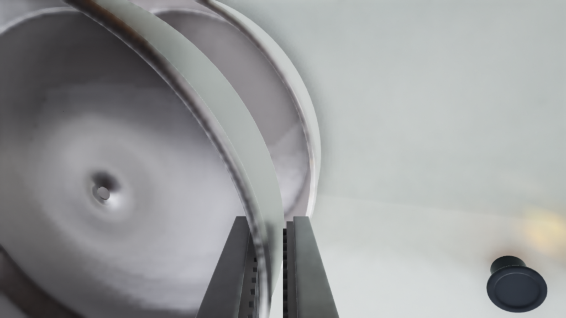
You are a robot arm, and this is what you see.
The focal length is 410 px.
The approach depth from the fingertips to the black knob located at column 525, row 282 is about 4.8cm.
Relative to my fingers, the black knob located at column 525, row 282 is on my right.
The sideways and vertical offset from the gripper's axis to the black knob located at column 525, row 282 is 11.3cm to the right and 4.6cm down.
